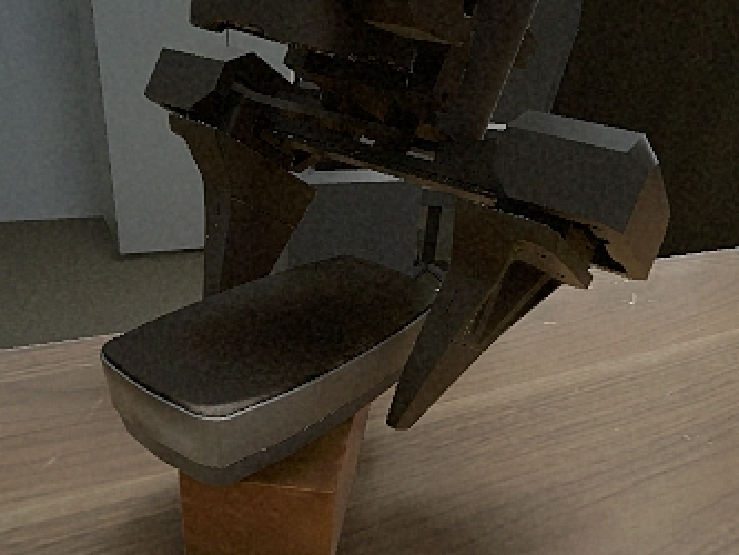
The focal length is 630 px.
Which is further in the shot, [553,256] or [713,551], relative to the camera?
[713,551]

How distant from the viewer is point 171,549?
205 millimetres

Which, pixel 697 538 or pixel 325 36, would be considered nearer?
pixel 325 36

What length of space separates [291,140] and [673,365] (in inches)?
9.50

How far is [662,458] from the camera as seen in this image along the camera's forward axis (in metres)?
0.259

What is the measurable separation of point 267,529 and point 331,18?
139 mm

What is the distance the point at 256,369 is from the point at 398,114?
0.098 m

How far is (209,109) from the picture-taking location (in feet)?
0.794

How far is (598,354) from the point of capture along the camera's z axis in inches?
13.40

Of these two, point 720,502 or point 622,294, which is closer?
point 720,502

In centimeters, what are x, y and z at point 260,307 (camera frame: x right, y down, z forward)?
(-3.5, 1.0, 21.5)

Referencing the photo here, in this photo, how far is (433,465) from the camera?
248mm

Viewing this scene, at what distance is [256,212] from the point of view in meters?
0.247

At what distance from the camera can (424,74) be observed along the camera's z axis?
0.184 metres

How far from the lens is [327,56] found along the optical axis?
20.9 cm

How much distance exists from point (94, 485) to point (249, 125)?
0.139 metres

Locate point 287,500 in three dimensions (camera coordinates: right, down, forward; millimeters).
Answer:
(-23, 64, 180)
